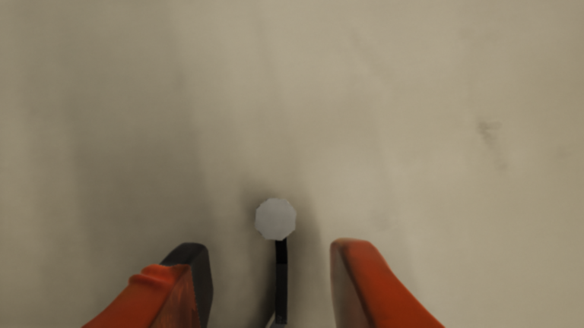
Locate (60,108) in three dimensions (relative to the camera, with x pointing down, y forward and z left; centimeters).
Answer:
(-2.4, 14.5, 9.9)

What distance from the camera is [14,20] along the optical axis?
150mm

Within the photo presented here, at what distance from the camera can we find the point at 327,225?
13.8 cm

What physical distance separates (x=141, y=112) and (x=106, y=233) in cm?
5.2

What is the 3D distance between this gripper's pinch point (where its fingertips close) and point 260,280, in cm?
5.1

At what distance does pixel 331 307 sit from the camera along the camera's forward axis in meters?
0.134

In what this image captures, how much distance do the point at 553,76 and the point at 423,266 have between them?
100 mm

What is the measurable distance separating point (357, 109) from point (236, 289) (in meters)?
0.089

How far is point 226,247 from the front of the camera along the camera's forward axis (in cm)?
13.7

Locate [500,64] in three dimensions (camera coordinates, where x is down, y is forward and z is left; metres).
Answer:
(-0.043, 0.146, -0.090)

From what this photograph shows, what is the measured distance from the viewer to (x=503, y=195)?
13.9cm

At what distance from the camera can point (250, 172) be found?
5.54 inches

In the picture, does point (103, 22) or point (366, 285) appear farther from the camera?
point (103, 22)

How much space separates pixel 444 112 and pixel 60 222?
6.55 inches

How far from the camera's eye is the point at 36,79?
0.480ft

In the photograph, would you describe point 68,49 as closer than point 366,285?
No

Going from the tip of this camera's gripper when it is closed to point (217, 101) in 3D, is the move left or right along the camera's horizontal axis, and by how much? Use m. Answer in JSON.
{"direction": "left", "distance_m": 0.027}

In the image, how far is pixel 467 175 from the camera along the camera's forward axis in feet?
0.460

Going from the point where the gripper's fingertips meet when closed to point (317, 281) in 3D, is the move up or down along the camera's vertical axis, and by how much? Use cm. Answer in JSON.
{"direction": "down", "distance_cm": 1.9}

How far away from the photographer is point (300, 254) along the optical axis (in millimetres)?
136

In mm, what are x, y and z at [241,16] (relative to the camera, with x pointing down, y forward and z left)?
(-66, 150, 22)

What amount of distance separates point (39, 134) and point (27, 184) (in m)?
0.021

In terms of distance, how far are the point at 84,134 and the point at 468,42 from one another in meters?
0.170

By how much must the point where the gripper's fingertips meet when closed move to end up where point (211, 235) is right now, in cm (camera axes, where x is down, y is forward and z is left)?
(0.1, 4.9, 2.8)
